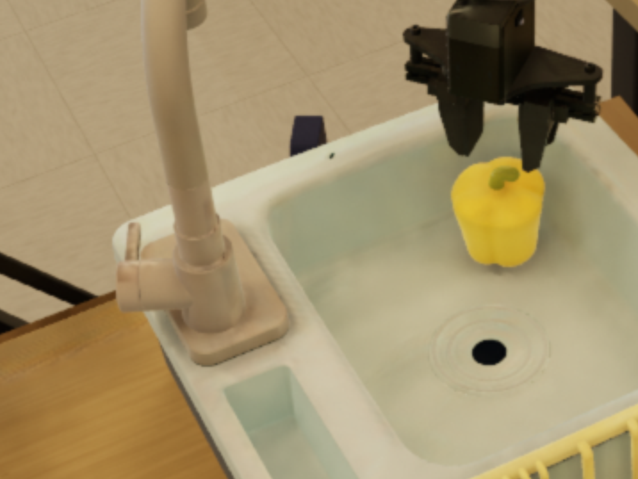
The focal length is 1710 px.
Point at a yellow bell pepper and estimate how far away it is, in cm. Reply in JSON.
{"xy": [510, 196], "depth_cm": 89.1}
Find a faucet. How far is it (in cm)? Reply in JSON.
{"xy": [220, 278], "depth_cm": 79.1}
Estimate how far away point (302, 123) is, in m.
0.991
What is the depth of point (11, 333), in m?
0.972
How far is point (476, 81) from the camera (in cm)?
80.5
